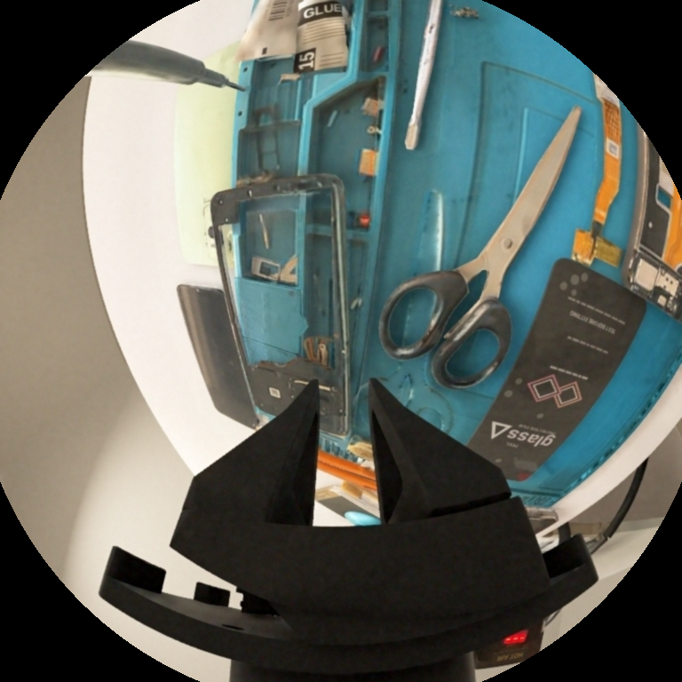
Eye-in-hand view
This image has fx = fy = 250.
What's the range from the camera to the orange flex cable at 595,246?
The camera sees the orange flex cable at 595,246 at a depth of 67 millimeters.
Taking the black handled scissors at 533,191 as the reference, how far behind it is the spot at pixel 416,289 in depth?
The depth gap between the black handled scissors at 533,191 and the farther spot at pixel 416,289 is 47 millimeters.
the spot at pixel 240,572 further than 70 millimeters from cam
no
Find the real distance, not the image one, between the grey screwdriver at 216,82 and the spot at pixel 396,501.
The straight-line distance between the grey screwdriver at 216,82 and the spot at pixel 396,501 is 195 millimeters.
Which is nearest the camera out of the spot at pixel 371,270 and the spot at pixel 304,438?
Comparing the spot at pixel 371,270 and the spot at pixel 304,438, the smaller distance from the camera belongs to the spot at pixel 304,438.
what depth is the black replacement screen at 590,312 at
The z-distance from the camera to the black replacement screen at 590,312 is 81 millimeters.
The grey screwdriver at 216,82 is how far from the camera?
The z-distance from the camera to the grey screwdriver at 216,82 is 61 millimeters.
